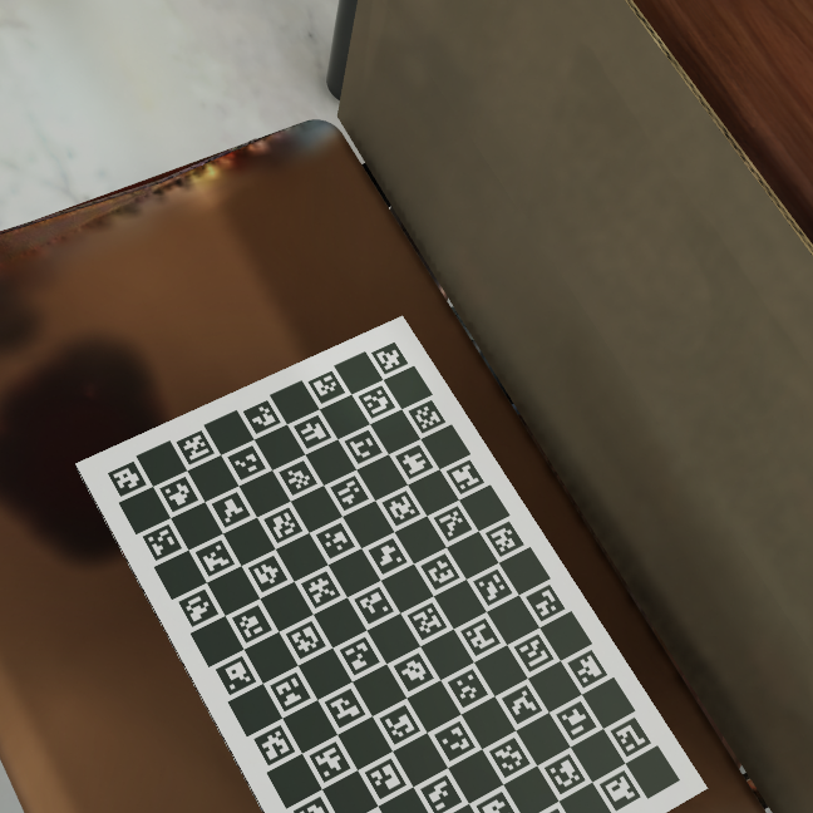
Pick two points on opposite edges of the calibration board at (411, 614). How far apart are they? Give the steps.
Actual span ≈ 20.0 cm
Edge pixels: (217, 727), (544, 537)
Span in the image = √((544 − 217)² + (727 − 537)²) = 378 px
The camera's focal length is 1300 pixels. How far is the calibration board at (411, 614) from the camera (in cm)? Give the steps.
Depth = focal length × actual span / span in the image = 1300 × 20.0 / 378 = 68.8 cm
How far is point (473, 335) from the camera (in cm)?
90.3
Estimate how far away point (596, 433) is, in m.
0.805
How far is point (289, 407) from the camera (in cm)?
69.9
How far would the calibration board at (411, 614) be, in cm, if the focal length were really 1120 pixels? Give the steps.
Depth = focal length × actual span / span in the image = 1120 × 20.0 / 378 = 59.3 cm
